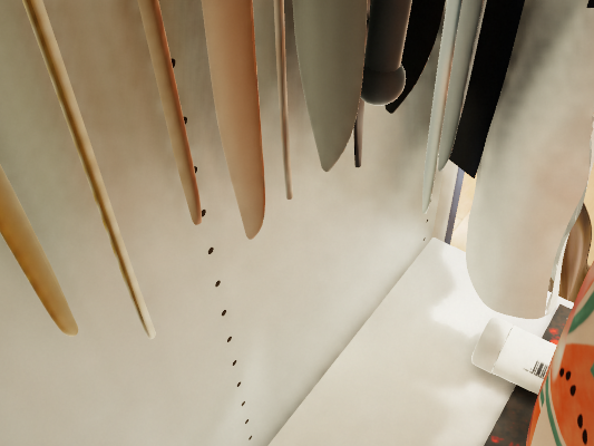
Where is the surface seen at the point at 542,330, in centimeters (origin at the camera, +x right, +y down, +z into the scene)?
(25.8, 11.3, 67.3)

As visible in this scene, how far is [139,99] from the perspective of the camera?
273 mm

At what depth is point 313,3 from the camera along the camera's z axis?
30.4 cm

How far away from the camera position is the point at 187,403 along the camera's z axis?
43.3cm

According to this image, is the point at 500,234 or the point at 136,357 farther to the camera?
the point at 500,234

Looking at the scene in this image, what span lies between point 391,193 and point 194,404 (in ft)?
0.88

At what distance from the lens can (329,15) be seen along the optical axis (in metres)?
0.29

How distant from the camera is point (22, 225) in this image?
0.638ft

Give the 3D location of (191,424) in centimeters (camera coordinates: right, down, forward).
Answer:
(-7.6, 14.4, 45.1)

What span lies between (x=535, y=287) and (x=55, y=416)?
390mm

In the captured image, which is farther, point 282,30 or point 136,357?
point 136,357

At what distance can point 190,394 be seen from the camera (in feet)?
1.41

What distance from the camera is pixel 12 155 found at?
0.23 metres

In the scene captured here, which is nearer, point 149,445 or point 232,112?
point 232,112

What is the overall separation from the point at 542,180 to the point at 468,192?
1.62 m

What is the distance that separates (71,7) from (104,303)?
0.483 ft

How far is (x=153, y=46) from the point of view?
207 mm
